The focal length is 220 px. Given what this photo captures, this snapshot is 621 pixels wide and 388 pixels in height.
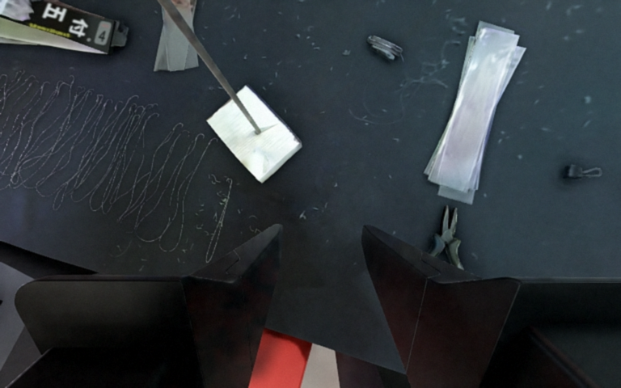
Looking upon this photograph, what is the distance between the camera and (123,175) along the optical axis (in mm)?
276

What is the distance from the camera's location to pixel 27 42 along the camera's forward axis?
29.9 cm

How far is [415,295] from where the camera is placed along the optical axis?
0.210 ft

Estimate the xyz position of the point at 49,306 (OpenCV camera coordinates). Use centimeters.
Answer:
(-4.4, 1.9, 3.6)

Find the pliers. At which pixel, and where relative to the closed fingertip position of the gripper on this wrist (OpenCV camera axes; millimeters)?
(438, 245), offset (138, 37, 134)

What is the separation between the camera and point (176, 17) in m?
0.103

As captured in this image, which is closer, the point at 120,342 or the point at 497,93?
the point at 120,342

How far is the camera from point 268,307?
0.084m

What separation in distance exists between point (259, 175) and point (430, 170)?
0.205 meters

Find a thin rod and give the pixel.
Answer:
[194, 42]

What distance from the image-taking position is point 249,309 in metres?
0.065

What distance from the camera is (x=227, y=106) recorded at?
0.869ft

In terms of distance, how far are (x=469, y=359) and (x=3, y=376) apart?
0.492m

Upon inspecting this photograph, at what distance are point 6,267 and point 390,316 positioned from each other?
45.1 centimetres

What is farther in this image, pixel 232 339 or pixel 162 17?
pixel 162 17

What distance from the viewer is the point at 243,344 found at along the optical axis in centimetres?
6.2

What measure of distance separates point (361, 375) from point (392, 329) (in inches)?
19.42

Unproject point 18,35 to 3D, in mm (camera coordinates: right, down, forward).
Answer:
(-399, -216, 297)
